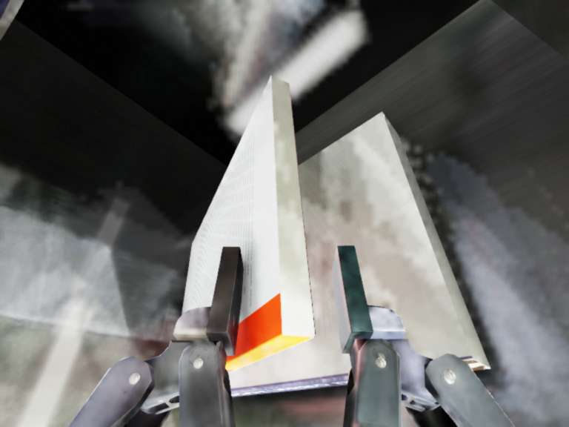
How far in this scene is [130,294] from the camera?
0.249 metres

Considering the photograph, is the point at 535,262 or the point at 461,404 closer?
the point at 461,404

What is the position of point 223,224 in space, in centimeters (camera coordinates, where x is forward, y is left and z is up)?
(19.3, 4.1, -0.7)

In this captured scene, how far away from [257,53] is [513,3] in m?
0.217

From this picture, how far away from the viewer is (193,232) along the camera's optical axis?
0.327m

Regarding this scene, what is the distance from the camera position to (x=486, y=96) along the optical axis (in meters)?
0.215

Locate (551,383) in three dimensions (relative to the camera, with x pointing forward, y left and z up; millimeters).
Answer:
(128, -119, -76)

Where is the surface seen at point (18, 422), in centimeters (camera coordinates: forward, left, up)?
(17.1, 15.8, -12.5)

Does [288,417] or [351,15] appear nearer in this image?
[288,417]

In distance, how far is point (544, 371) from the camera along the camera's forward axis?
0.429 feet

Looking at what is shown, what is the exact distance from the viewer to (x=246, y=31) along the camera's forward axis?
0.282m

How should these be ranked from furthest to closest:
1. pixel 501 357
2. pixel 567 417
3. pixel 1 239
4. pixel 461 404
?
pixel 1 239
pixel 501 357
pixel 567 417
pixel 461 404

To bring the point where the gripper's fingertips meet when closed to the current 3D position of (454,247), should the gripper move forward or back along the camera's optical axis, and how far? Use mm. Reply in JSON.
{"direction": "forward", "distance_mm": 54}

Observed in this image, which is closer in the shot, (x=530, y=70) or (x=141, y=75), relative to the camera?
(x=530, y=70)

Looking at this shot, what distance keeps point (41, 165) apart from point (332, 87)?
291 millimetres

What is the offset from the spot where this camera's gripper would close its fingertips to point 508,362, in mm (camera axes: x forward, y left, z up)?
(13, -108, -54)

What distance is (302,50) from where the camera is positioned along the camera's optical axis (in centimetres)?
29.7

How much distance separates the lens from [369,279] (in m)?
0.174

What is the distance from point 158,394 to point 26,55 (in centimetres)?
33.7

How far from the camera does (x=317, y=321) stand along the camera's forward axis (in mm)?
185

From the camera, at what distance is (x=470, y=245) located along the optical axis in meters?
0.175

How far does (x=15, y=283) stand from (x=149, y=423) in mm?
174

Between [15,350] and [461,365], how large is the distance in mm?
247

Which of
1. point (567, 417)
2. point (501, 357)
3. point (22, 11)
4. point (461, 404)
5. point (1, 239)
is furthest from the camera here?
point (22, 11)

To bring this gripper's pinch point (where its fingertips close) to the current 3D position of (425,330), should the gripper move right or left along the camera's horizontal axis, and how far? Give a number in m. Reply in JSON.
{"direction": "right", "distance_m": 0.067}

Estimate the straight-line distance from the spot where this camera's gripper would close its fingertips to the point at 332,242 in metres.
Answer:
0.086

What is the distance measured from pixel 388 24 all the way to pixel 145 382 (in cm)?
33.4
